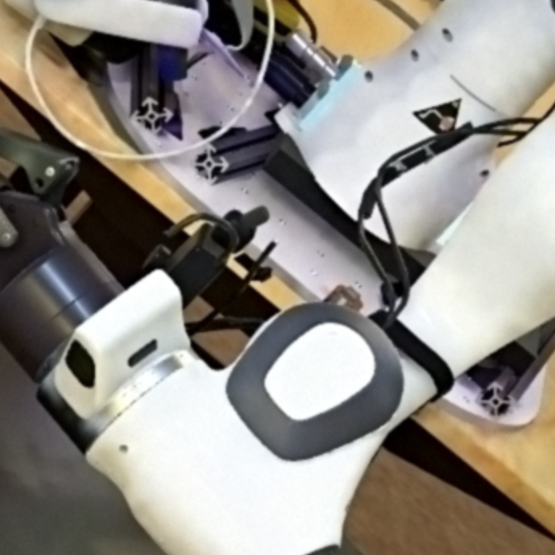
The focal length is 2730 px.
1. distance camera the spot at pixel [478, 81]
Measure in m. Return JSON.
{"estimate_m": 2.14}
2. Guess how far the spot at pixel [336, 328] is from the lens. Measure in m. Return JSON.
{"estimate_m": 1.56}
3. whether the spot at pixel [488, 371] is farther from the viewer than the spot at pixel [368, 10]
Return JSON.
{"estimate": false}
4. The spot at pixel [152, 299] and the spot at pixel [357, 244]: how much farther off is the second one in m? Return JSON.
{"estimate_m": 0.71}
5. Estimate the distance between the camera and the spot at pixel [505, 436]. Measure in m. Return JSON.
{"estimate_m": 2.22}
